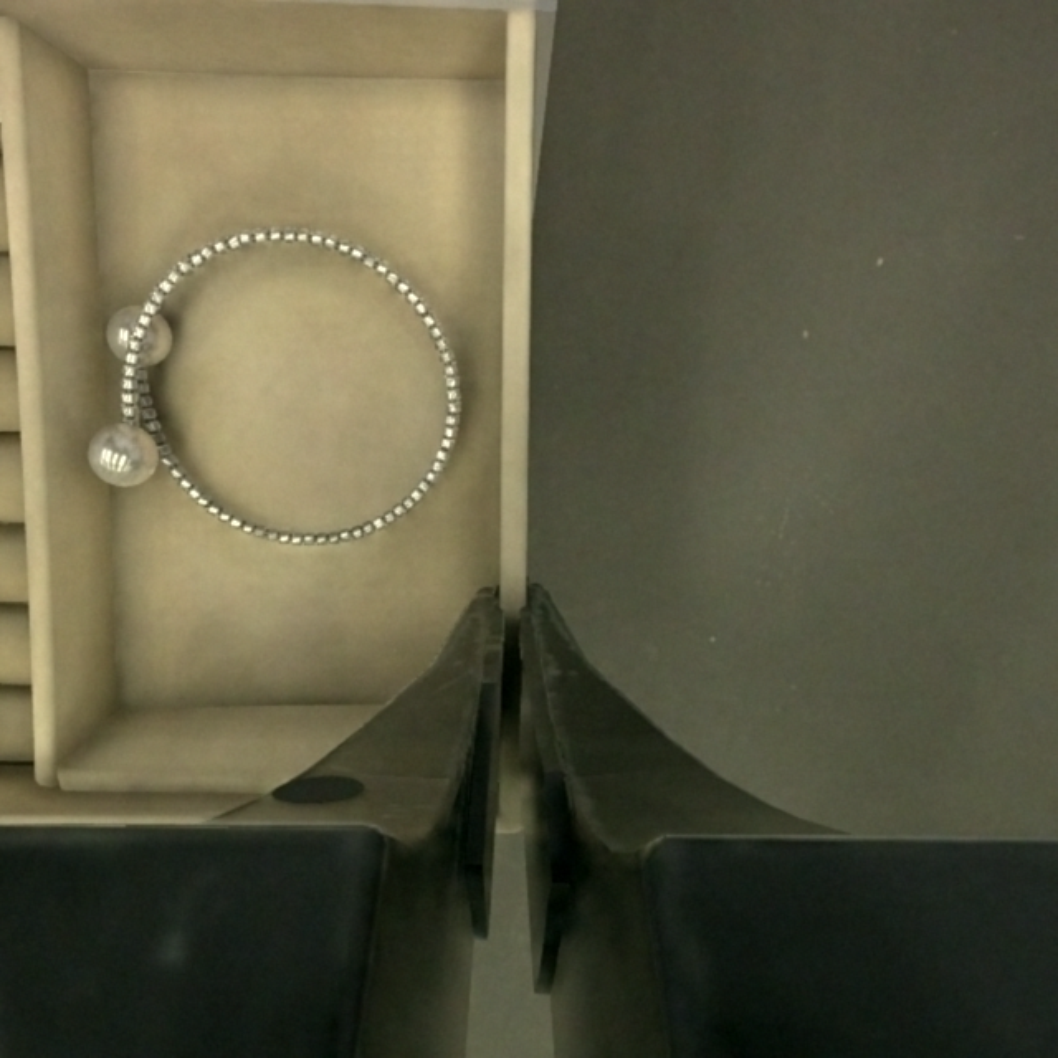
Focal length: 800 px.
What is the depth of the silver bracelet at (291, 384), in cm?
13.6
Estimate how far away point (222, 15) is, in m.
0.120
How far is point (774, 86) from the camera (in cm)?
21.5
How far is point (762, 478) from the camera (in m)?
0.225
